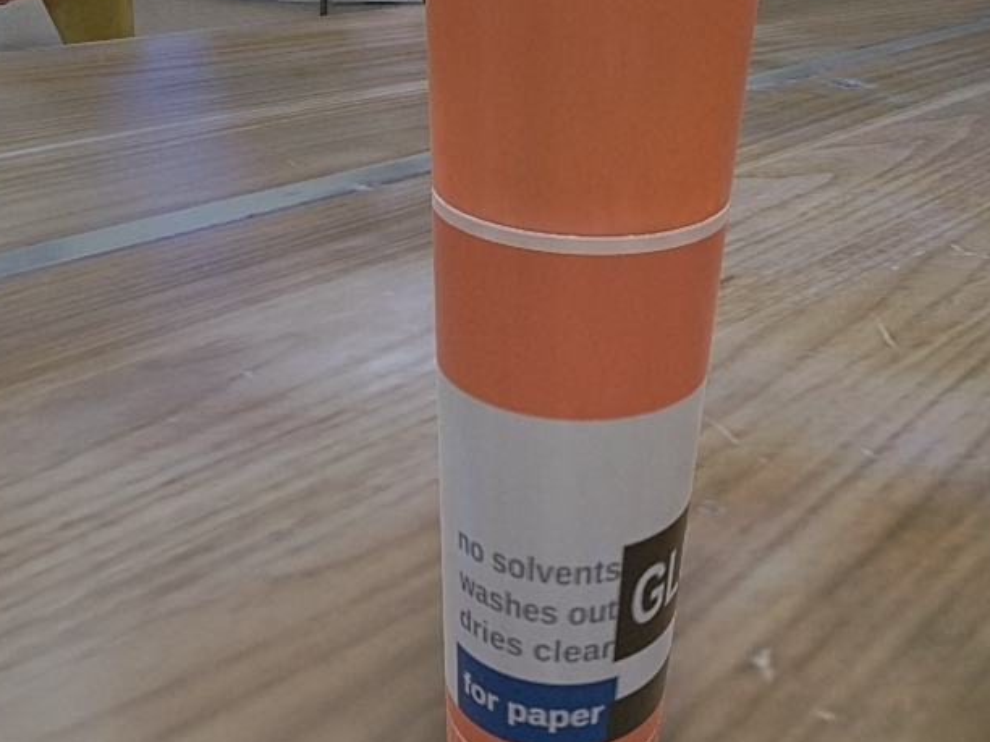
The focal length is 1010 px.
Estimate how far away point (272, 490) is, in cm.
18.4
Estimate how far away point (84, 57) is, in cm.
48.3
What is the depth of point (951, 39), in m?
0.608
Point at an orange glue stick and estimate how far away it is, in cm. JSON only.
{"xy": [579, 480], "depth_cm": 9.0}
